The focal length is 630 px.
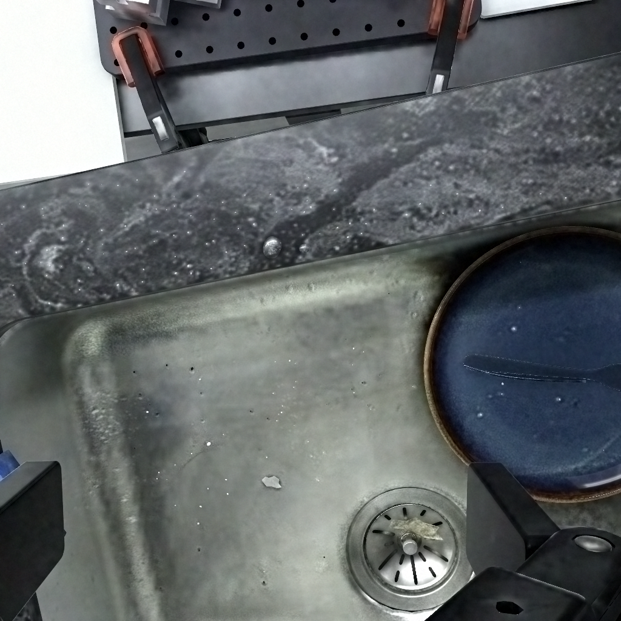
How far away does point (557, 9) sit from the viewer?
49.6 centimetres

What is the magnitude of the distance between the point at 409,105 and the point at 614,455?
1.097 feet

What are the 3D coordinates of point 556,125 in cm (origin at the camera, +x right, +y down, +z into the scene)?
(15.0, -11.2, 38.3)

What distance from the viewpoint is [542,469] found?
1.716 feet

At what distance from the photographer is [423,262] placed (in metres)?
0.527

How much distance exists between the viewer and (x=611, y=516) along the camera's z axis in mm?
541

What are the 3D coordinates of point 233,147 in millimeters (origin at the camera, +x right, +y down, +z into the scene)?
(-49, -103, 399)

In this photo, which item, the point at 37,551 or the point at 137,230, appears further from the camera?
the point at 137,230

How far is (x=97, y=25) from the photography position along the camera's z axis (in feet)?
1.667

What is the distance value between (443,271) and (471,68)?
164mm

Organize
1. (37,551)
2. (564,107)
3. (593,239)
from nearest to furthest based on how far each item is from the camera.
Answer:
(37,551) < (564,107) < (593,239)

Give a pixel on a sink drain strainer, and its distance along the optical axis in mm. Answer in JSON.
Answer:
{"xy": [412, 559], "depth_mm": 583}

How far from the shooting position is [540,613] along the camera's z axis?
6.4cm

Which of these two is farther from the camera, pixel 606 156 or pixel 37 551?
pixel 606 156

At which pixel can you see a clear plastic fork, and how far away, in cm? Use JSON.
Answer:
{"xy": [609, 376], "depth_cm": 51.0}

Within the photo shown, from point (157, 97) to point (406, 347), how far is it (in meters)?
0.285

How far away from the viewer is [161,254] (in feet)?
1.339

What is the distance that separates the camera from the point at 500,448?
0.526m

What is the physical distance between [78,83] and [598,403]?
0.502 meters
